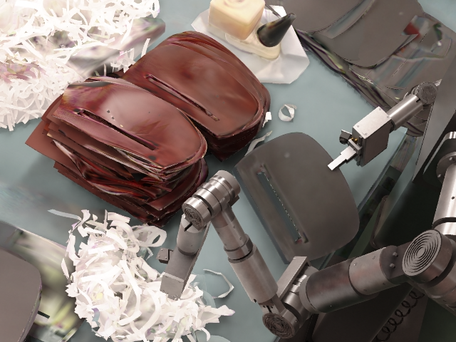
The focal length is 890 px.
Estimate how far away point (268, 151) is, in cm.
214.2
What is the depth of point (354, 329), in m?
2.583
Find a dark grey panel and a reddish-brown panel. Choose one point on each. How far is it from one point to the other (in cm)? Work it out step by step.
Dark grey panel: pixel (330, 218), depth ≈ 206.0 cm
Reddish-brown panel: pixel (214, 83), depth ≈ 216.6 cm
Offset across the image ≈ 42.0 cm
Depth offset = 216.6 - 206.0 = 10.6 cm
Total distance = sqrt(offset across the image^2 + depth offset^2) = sqrt(42.0^2 + 10.6^2) = 43.3 cm
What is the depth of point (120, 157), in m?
1.897
